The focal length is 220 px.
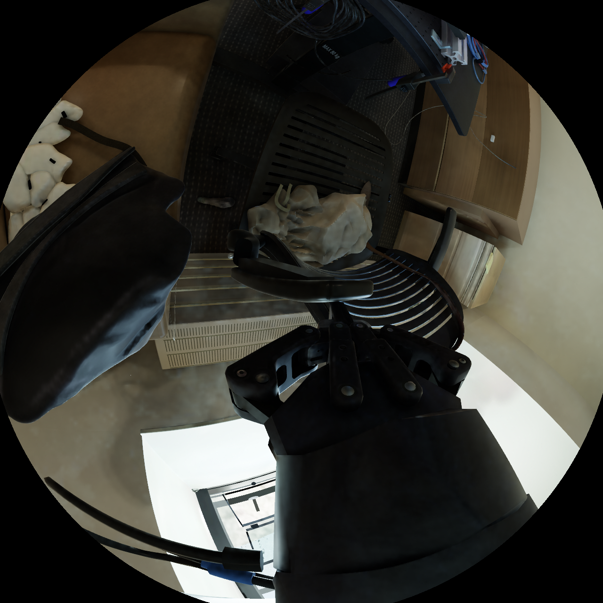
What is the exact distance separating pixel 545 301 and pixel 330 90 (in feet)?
6.002

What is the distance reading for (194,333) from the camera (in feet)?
1.324

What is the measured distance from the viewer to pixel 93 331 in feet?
0.455

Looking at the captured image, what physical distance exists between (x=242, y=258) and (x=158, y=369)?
13.13 inches

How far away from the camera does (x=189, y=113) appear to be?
326mm

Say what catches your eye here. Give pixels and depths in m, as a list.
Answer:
- black backpack (128, 263): 0.177 m
- office chair (302, 283): 0.151 m

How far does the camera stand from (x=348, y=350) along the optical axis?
9.5cm

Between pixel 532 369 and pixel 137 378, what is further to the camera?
pixel 532 369

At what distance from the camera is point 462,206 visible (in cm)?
86.5

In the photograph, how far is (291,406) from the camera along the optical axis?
0.241ft

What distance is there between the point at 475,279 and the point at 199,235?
1379 millimetres

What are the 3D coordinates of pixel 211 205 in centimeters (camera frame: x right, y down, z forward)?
(-36.2, -38.5, 76.2)

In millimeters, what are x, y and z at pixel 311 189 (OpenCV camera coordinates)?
(26, -290, 511)

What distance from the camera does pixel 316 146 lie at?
19.76 inches

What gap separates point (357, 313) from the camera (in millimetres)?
369

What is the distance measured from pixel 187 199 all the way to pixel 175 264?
68.1cm

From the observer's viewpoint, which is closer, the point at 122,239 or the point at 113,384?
the point at 122,239

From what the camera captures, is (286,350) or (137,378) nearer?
(286,350)
